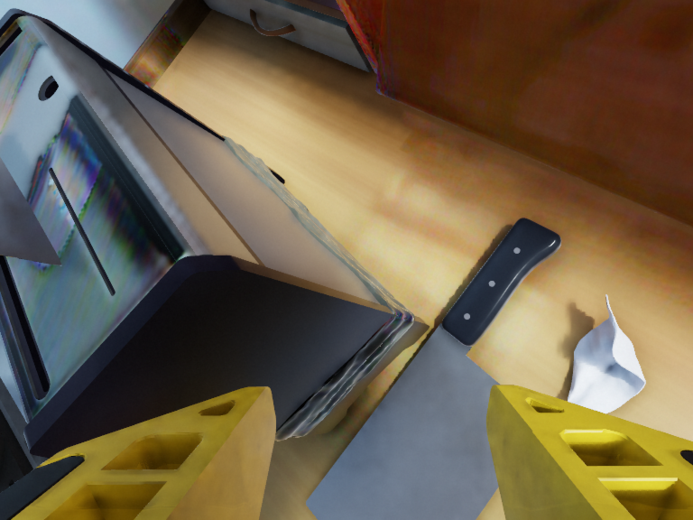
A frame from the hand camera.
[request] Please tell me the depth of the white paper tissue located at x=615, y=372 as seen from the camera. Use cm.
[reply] around 24.1cm
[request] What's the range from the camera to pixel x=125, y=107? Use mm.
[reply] around 205mm
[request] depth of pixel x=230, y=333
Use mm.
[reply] around 147mm
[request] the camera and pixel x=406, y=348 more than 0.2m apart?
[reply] yes
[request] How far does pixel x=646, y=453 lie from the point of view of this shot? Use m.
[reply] around 0.060m
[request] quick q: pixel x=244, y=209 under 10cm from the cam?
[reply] no
